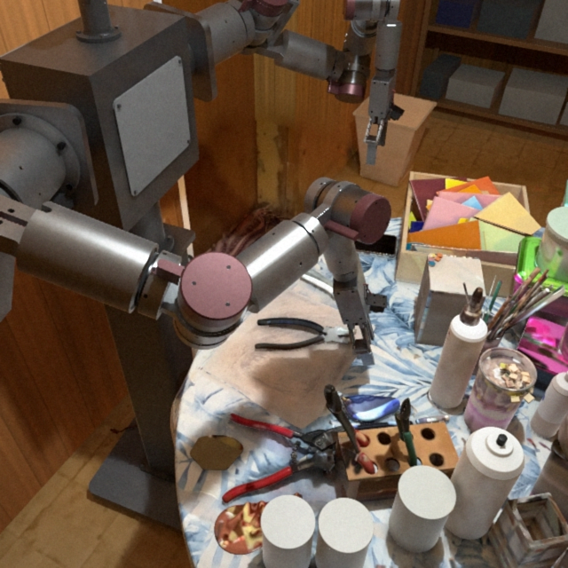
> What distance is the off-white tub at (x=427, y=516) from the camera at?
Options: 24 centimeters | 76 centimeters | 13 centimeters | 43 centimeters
76 centimeters
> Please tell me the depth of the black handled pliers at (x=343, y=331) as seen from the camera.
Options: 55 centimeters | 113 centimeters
113 centimeters
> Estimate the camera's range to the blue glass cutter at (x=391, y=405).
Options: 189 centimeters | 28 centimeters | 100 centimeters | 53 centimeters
100 centimeters
